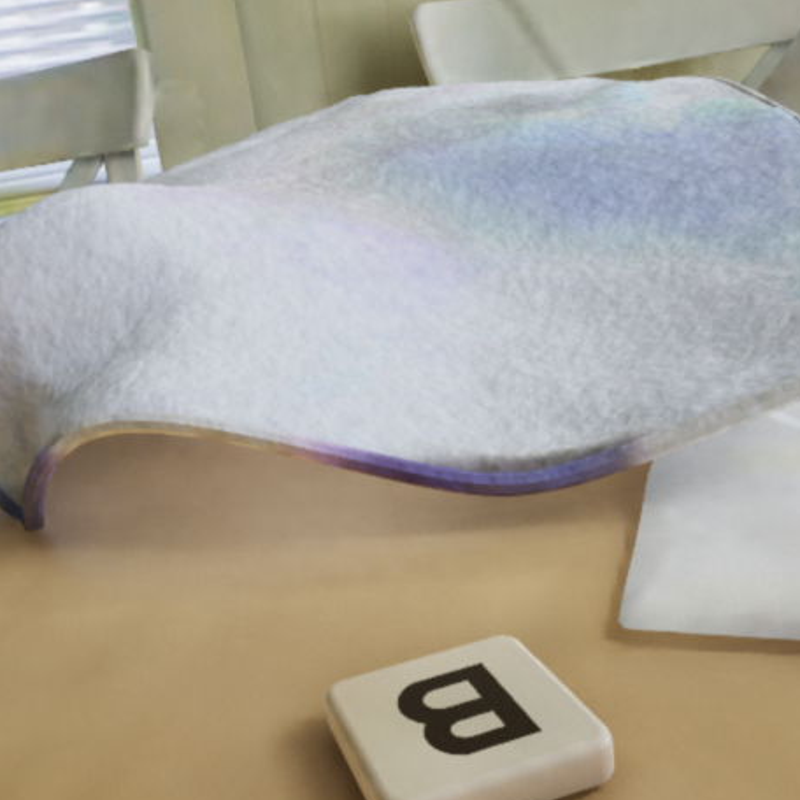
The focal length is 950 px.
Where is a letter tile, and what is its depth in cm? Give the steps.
Position in the image: (442, 753)
Edges: (352, 772), (575, 698)
Size in pixels = √((575 − 352)² + (772 − 698)²) = 235 px
Physical size ≈ 1.9 cm
Depth = focal length × physical size / size in pixels = 950 × 1.9 / 235 = 7.7 cm
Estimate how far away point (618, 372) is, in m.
0.14
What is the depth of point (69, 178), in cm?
94.9
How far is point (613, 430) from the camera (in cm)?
12.3
